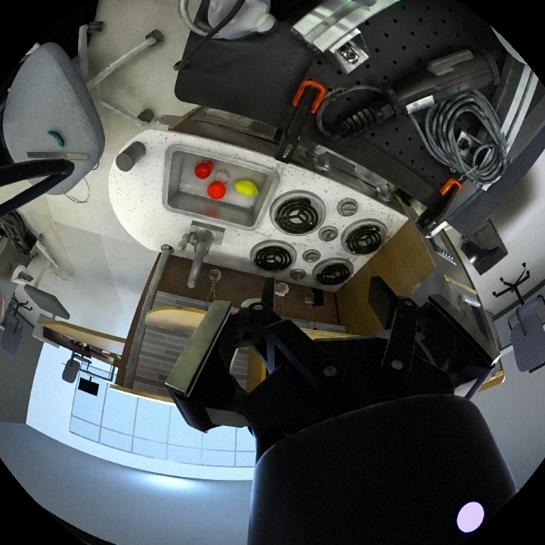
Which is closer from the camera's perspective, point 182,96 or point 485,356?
point 485,356

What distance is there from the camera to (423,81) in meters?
0.143

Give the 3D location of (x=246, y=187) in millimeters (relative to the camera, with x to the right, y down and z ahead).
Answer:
(-61, -199, 506)

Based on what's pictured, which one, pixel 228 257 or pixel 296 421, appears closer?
pixel 296 421

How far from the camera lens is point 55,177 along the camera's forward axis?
0.049 metres

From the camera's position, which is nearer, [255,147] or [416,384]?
[416,384]

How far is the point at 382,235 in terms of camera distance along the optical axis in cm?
56.8

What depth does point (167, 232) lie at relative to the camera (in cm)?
58.2

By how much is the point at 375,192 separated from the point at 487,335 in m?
0.494

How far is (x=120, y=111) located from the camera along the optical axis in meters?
0.602

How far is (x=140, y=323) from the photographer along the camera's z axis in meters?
0.474

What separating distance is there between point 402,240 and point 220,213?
485 millimetres

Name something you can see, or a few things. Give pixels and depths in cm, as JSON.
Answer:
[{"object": "ruler", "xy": [69, 155], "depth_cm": 42.1}, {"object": "grey cylinder", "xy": [136, 152], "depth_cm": 35.3}, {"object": "tap spout", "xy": [197, 264], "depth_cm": 41.8}, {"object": "grey chair", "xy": [78, 133], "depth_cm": 37.7}, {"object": "grey cable", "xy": [495, 173], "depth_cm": 18.6}]

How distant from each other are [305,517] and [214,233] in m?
0.580

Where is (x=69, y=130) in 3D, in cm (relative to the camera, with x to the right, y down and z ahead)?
(-56.6, -39.7, 36.0)

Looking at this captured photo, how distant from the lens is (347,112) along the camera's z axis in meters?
0.215

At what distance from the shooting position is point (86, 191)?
1.025 m

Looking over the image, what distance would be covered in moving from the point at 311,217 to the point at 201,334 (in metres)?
0.472
